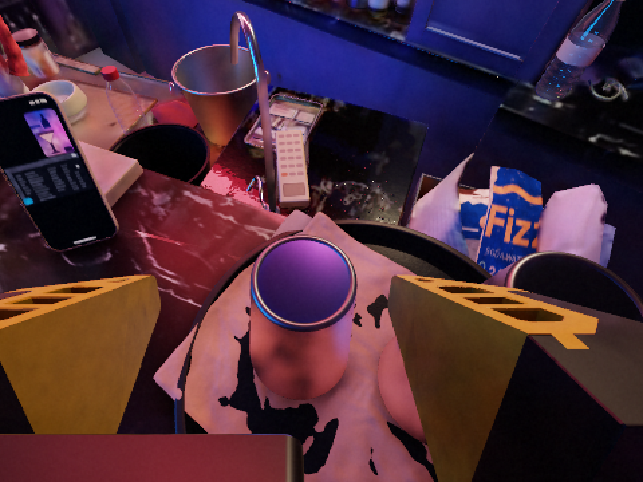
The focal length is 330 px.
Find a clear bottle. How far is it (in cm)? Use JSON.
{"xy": [560, 67], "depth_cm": 84.0}
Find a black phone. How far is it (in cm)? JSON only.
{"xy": [42, 125], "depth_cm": 30.8}
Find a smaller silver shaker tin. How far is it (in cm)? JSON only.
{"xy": [318, 322], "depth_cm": 17.0}
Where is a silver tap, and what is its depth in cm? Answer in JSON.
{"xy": [249, 36], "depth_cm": 28.0}
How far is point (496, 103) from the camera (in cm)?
104.3
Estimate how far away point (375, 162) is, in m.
0.558
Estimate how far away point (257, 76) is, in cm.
28.6
